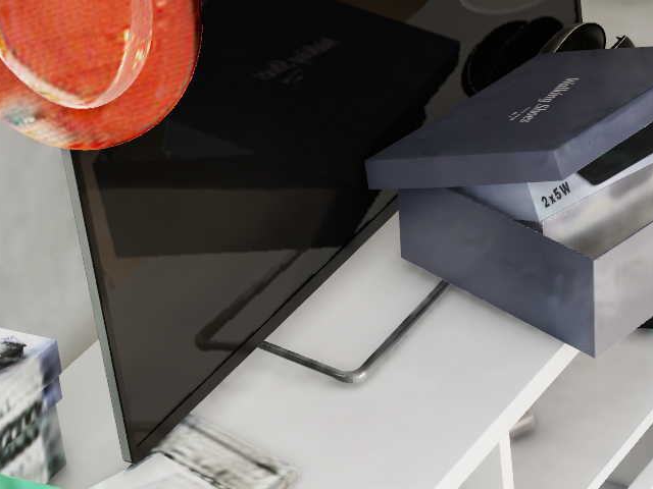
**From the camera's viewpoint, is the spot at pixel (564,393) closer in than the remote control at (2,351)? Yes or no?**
No.

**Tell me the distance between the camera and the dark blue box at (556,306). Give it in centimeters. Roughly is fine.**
303

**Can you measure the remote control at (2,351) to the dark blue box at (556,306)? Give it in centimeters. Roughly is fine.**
57

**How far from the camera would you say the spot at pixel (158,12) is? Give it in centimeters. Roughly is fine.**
264

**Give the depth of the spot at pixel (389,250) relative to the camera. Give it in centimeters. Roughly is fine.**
323

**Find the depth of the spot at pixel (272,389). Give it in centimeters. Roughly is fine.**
303

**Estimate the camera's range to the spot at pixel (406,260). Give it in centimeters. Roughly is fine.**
318

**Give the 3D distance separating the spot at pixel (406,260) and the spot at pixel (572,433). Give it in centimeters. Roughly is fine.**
27

